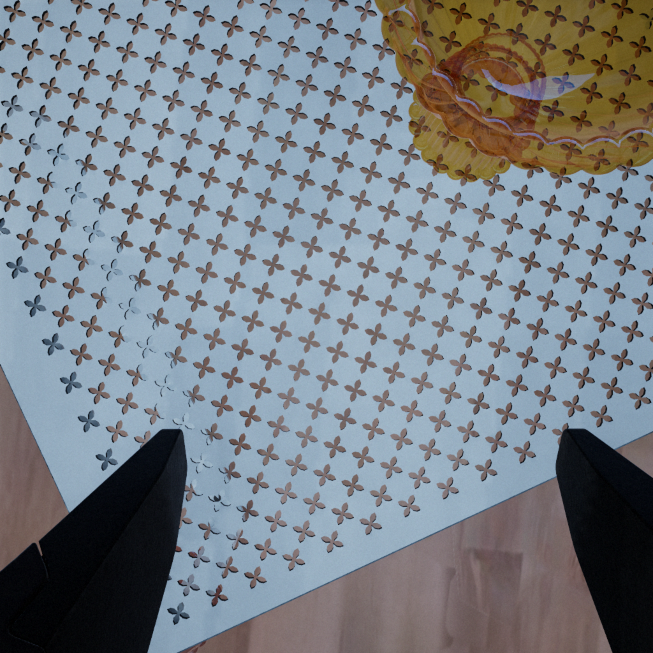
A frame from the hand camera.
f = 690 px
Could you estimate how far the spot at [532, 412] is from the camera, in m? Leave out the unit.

0.211

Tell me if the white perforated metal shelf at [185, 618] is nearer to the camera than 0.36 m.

yes

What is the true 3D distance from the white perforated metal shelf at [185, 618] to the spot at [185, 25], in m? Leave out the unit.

0.182

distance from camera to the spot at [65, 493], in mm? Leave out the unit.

211

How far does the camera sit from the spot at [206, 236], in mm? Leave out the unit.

211

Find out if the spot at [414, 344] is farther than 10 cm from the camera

yes

